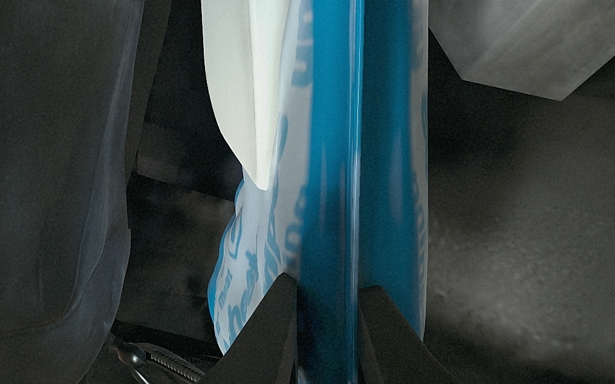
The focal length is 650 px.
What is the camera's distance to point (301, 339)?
0.367ft

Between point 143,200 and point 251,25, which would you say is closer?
point 251,25

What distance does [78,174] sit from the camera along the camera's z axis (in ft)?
0.519

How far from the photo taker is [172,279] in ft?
1.117

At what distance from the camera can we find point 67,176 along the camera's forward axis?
155 millimetres

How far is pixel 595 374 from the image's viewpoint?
22.9cm

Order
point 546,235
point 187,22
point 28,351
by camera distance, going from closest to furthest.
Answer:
point 28,351, point 546,235, point 187,22

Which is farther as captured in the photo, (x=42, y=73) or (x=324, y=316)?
(x=42, y=73)

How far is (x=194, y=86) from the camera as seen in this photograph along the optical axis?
300 millimetres

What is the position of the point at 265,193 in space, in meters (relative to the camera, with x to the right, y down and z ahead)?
(-0.010, 0.000, 0.152)

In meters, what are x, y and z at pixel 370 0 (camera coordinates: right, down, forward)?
(0.009, -0.028, 0.095)

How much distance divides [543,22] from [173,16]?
0.574ft

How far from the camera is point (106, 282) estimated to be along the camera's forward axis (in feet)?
0.715

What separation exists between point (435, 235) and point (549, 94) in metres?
0.076

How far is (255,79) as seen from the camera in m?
0.124

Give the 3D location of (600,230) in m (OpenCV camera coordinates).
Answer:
(0.098, 0.013, 0.216)

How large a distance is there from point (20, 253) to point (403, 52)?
0.346 feet

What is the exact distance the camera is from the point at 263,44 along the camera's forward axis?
0.120 metres

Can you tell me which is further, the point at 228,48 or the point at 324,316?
the point at 228,48

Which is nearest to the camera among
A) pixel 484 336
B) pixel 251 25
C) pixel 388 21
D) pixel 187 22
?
pixel 388 21

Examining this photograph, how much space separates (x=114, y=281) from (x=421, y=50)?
0.517ft

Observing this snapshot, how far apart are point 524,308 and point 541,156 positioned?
5.7 centimetres
